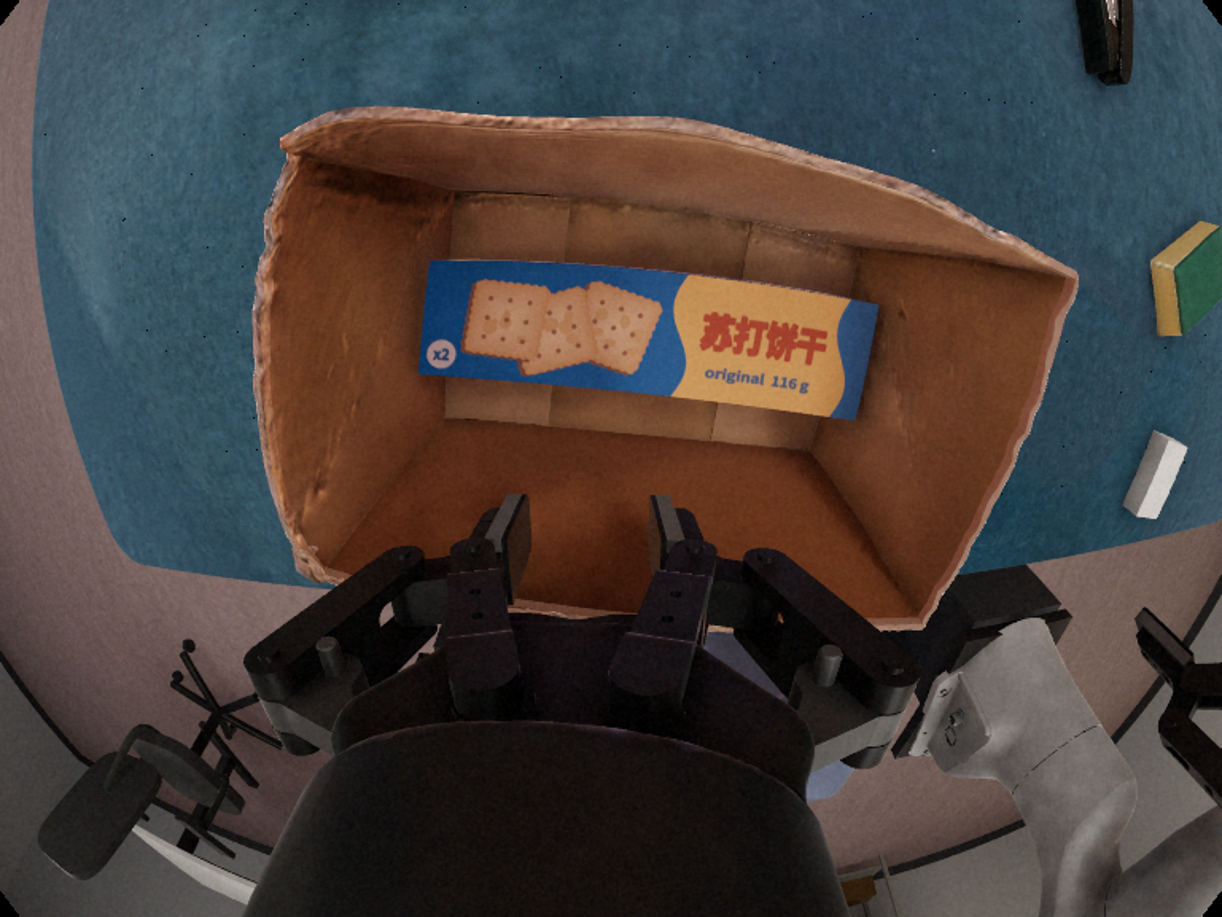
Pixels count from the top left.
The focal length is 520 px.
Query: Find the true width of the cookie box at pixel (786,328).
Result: 5.8 centimeters
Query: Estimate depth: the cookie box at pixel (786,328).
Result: 22.6 centimeters
